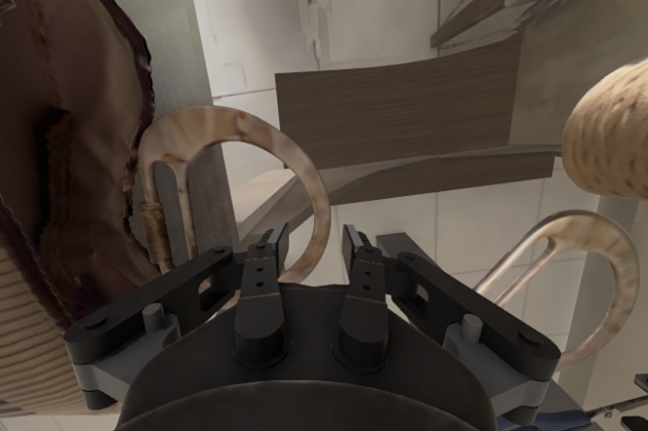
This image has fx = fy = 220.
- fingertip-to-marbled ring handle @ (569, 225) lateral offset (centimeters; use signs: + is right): 20
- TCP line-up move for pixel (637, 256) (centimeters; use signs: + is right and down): (26, 2)
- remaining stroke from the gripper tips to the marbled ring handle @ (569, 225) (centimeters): 2
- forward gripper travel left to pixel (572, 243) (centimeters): 2
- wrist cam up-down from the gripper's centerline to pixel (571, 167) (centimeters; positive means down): -5
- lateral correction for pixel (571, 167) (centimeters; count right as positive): 18
